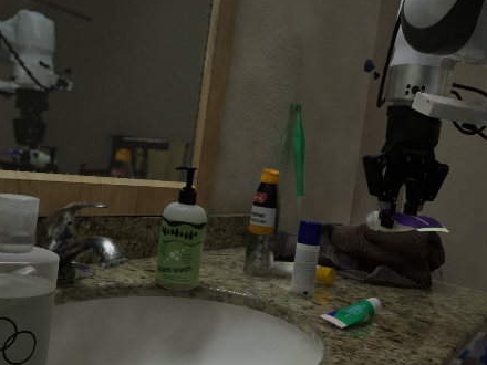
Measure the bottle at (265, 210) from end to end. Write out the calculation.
Physical span ≈ 19.6 cm
Edges: (256, 277), (271, 169)
Span in the image = sqrt((271 - 256)^2 + (277 - 169)^2) = 109 px
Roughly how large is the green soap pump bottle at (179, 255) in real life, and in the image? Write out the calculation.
Physical span ≈ 12.8 cm
Edges: (175, 289), (186, 204)
Span in the image = sqrt((186 - 175)^2 + (289 - 204)^2) = 86 px
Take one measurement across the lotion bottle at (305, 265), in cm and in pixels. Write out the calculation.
Physical span ≈ 12.0 cm
Edges: (301, 295), (311, 221)
Span in the image = sqrt((311 - 301)^2 + (295 - 221)^2) = 75 px
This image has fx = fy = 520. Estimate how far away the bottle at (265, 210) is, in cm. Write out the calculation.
Depth = focal length * physical span / span in the image = 520 * 19.6 / 109 = 93.5 cm
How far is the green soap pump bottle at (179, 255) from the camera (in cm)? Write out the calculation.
Depth = focal length * physical span / span in the image = 520 * 12.8 / 86 = 77.4 cm
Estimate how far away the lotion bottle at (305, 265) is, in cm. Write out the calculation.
Depth = focal length * physical span / span in the image = 520 * 12.0 / 75 = 83.2 cm
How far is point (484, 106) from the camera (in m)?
0.675
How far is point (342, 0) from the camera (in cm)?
154.6
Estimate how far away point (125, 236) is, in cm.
91.1
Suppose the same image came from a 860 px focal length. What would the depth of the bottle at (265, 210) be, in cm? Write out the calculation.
Depth = focal length * physical span / span in the image = 860 * 19.6 / 109 = 154.6 cm
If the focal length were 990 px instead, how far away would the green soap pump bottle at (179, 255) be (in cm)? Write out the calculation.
Depth = focal length * physical span / span in the image = 990 * 12.8 / 86 = 147.3 cm
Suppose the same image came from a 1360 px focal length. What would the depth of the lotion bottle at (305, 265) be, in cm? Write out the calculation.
Depth = focal length * physical span / span in the image = 1360 * 12.0 / 75 = 217.6 cm
